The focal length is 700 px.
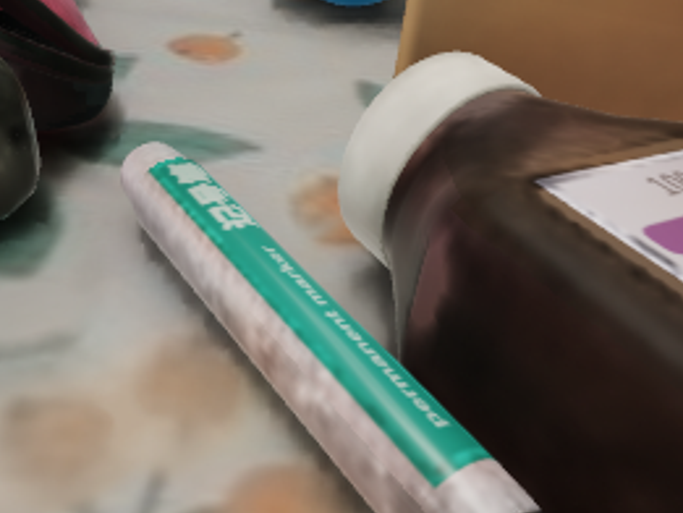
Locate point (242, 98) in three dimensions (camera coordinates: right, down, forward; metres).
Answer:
(-0.028, -0.041, 0.202)

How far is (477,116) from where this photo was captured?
110 mm

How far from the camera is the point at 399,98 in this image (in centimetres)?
11.9

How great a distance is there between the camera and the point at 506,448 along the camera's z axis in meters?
0.086

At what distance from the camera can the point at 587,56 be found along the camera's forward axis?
153mm

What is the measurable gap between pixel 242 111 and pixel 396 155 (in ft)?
0.298

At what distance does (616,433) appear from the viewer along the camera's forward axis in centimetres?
7.1

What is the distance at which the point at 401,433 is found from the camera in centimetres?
8.4

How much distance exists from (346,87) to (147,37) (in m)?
0.066

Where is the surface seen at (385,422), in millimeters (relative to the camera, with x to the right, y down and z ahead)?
(6, 21, 86)

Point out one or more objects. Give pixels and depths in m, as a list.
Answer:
- marker pen (208, 234): 0.117 m

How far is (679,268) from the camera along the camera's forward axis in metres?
0.078

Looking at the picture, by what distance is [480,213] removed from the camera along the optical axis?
86 millimetres
